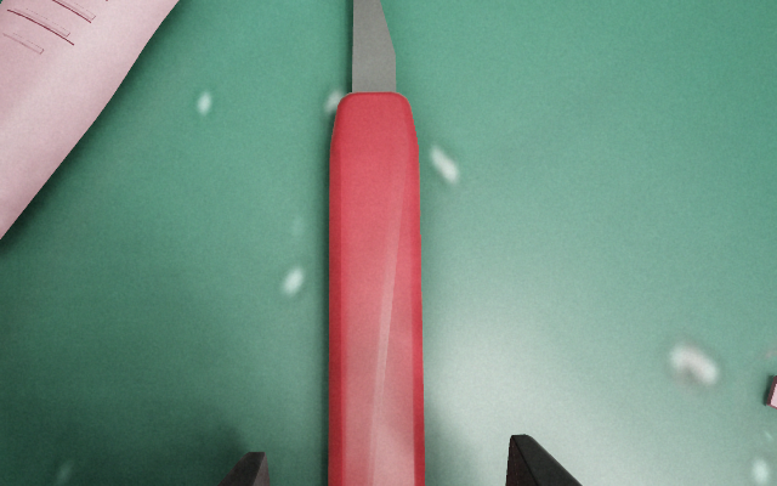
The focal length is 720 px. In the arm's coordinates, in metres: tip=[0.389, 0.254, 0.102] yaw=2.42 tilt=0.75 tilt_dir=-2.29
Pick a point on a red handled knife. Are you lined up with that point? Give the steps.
Red handled knife: at (386, 354)
Spot straight below the gripper: (387, 472)
Error right in the picture ≈ 0.001 m
Error up in the picture ≈ 0.021 m
Picture right, in the arm's axes = (cos(yaw), sin(yaw)) = (cos(2.42), sin(2.42)) = (-0.751, 0.661)
Picture up, in the arm's axes = (-sin(yaw), cos(yaw)) = (-0.661, -0.751)
Move = error right · picture right + error up · picture up = 0.001 · (-0.751, 0.661) + 0.021 · (-0.661, -0.751) = (-0.015, -0.015) m
Goal = tip + move = (0.389, 0.254) + (-0.015, -0.015) = (0.374, 0.239) m
Length of the move = √((-0.015)² + (-0.015)²) = 0.021 m
Lined up (within 0.02 m)? 0.021 ≥ 0.02, so no
